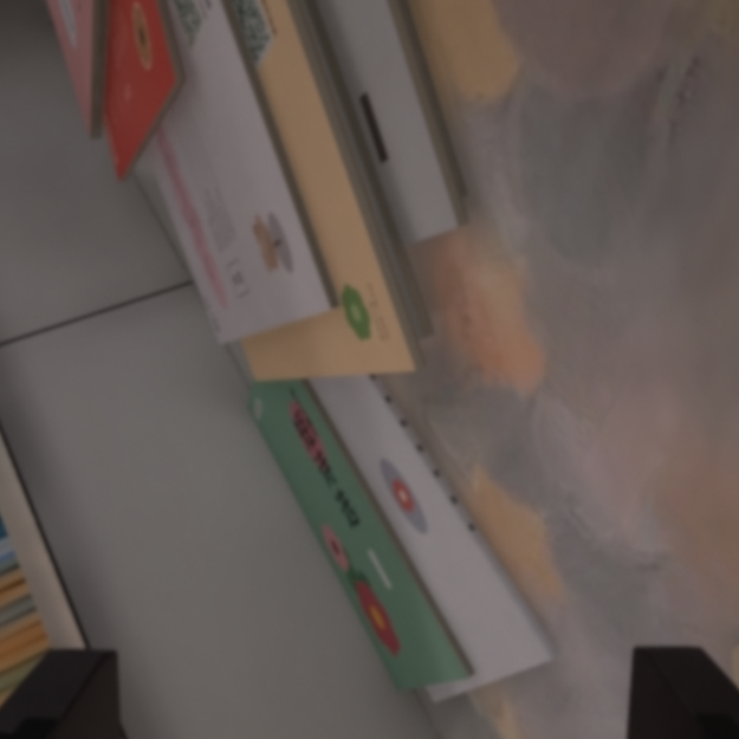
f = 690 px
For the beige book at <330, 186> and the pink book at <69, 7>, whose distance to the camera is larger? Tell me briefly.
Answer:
The pink book sits farther back.
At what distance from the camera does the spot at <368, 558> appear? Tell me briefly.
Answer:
Somewhere near 41.3 cm.
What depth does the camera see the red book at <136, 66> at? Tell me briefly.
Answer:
Roughly 38.2 cm from the viewpoint.
